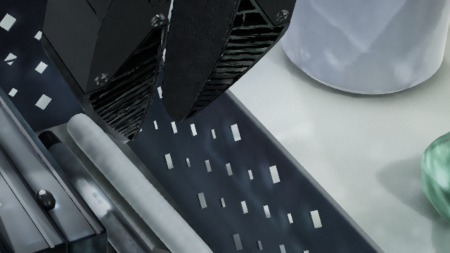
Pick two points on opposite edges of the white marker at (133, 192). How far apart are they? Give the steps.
Real size ~ 1.1 cm
Edges: (125, 200), (147, 180)
Size in the image = sqrt((147 - 125)**2 + (200 - 180)**2) = 30 px
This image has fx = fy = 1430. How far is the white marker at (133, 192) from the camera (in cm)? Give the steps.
Depth = focal length * real size / size in the image = 1430 * 1.1 / 30 = 52.4 cm
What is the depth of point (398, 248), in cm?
54.2
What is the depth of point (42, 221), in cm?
45.5
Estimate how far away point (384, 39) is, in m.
0.594
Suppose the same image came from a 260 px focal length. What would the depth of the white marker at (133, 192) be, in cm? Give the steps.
Depth = focal length * real size / size in the image = 260 * 1.1 / 30 = 9.5 cm
